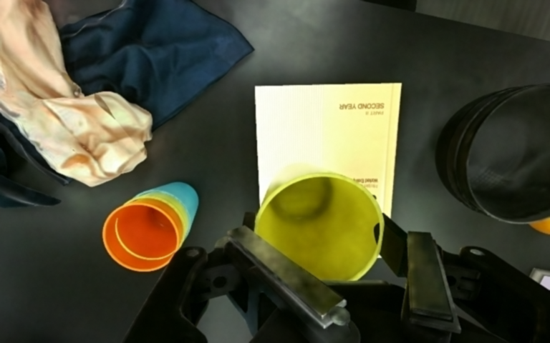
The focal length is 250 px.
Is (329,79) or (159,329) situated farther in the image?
(329,79)

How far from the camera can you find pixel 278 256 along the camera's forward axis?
0.093 m

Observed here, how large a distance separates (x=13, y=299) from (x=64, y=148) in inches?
13.01

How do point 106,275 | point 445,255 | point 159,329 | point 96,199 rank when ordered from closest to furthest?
1. point 159,329
2. point 445,255
3. point 96,199
4. point 106,275

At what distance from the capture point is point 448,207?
0.403m

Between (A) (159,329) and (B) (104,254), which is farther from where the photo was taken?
(B) (104,254)

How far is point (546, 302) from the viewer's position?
0.276 ft

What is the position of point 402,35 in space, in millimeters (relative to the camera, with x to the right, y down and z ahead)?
(175, -188, 347)

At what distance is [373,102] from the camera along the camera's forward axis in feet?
1.059

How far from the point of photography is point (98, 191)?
1.232 ft

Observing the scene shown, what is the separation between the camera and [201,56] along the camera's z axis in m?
0.325

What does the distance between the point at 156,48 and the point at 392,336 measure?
14.33 inches

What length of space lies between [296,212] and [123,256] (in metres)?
0.200

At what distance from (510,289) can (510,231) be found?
44.4 centimetres

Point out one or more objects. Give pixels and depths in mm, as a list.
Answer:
- yellow cup (178,207): 286 mm
- light peach cloth (104,136): 304 mm
- black bowl (442,174): 336 mm
- orange cup (140,219): 322 mm

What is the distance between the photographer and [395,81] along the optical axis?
1.178ft

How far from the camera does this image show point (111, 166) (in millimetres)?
296

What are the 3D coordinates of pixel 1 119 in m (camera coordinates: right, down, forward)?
(-0.318, -0.060, 0.294)
